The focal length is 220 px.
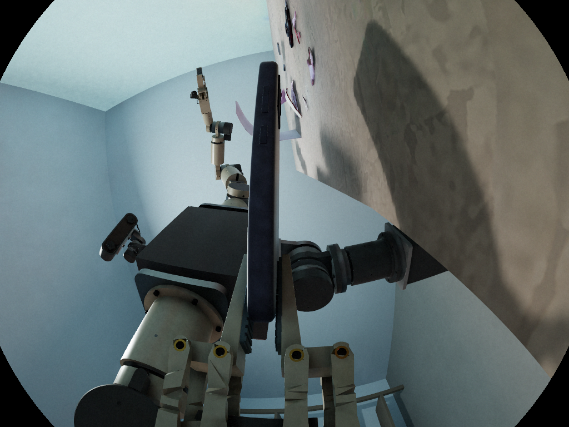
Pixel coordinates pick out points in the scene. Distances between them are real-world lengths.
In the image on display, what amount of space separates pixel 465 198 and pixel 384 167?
0.280 ft

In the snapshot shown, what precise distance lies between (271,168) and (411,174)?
0.273 feet

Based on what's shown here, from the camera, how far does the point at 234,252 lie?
41.0cm

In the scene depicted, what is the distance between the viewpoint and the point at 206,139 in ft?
6.020

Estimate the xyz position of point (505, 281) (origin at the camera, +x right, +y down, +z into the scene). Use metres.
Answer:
(0.082, 0.025, 0.047)

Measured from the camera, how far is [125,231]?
470mm

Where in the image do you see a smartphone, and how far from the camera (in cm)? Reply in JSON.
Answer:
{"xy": [261, 160], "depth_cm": 10.7}

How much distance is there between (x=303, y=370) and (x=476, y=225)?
91mm

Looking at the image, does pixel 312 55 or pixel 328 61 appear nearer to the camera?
pixel 328 61

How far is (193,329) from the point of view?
271 millimetres

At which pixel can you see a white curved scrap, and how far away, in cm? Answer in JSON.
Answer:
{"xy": [287, 99], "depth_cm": 64.2}

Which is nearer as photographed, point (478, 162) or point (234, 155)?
point (478, 162)

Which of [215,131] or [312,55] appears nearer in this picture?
[312,55]

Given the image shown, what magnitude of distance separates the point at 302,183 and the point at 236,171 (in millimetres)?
1007

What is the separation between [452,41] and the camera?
1.85 inches

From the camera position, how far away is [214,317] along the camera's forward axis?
31.9 cm

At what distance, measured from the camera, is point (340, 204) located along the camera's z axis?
189.8 centimetres

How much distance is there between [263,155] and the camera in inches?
4.23

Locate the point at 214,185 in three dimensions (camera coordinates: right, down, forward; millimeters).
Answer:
(-637, -251, 1897)
